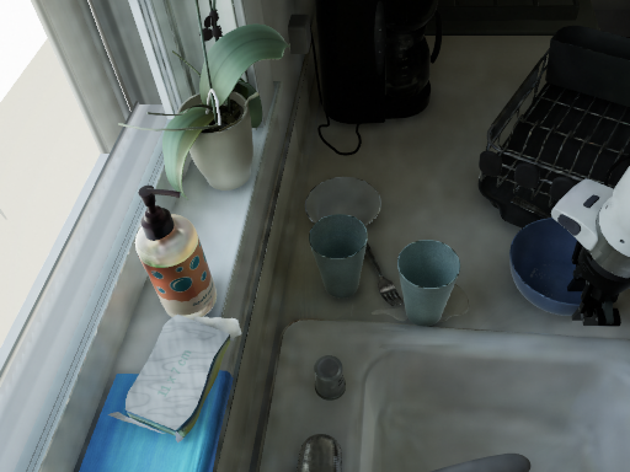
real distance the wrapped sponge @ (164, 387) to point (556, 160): 0.808m
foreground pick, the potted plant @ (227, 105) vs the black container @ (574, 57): The potted plant
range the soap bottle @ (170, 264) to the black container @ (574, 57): 0.918m
